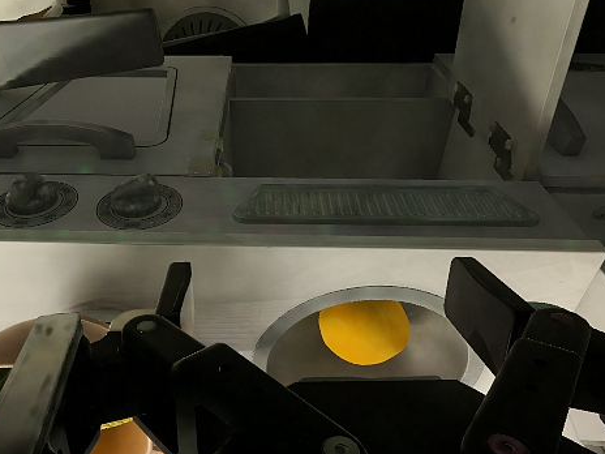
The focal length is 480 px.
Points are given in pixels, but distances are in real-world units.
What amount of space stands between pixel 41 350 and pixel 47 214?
24.6cm

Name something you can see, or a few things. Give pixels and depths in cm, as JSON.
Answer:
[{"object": "cabinet door", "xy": [536, 4], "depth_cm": 35.3}, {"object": "oven knob", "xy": [31, 191], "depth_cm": 30.4}]

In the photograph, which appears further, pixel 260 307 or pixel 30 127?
pixel 30 127

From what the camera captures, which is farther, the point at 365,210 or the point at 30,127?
the point at 30,127

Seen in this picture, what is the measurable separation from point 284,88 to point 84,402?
0.556 m

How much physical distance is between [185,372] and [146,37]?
0.418m

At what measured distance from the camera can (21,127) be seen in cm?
34.8

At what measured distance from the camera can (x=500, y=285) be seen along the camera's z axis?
5.73 inches

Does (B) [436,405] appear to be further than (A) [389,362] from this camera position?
No

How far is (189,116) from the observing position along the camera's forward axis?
0.442 m

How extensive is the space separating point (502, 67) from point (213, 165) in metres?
0.240

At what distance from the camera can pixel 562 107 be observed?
421mm

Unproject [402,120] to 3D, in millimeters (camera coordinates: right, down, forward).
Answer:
(103, -113, 535)

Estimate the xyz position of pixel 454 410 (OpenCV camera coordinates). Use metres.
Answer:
(0.028, 0.034, 0.094)

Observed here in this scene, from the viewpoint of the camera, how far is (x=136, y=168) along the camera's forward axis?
359 millimetres

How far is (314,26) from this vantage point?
0.662 metres

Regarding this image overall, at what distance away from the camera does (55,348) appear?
0.304 feet

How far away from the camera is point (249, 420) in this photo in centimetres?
7.9
